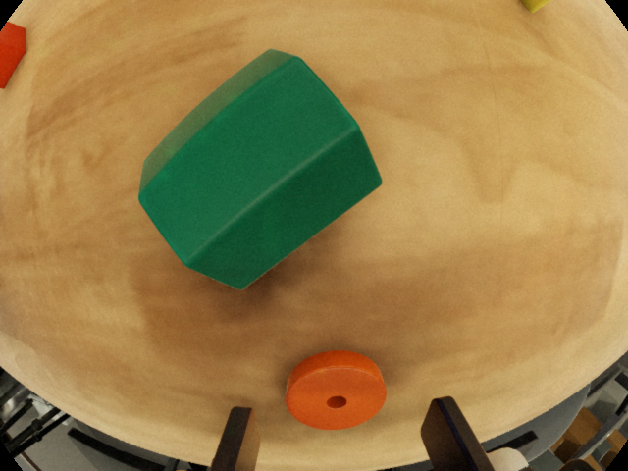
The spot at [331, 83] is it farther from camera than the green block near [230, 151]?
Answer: Yep
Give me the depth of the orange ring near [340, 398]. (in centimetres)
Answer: About 8.5 cm
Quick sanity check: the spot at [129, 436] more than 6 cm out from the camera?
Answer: Yep
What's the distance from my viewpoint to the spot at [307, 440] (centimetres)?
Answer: About 9.8 cm
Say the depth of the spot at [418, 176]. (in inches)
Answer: About 2.9 in
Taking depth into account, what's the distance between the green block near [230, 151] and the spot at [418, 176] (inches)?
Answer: About 2.3 in
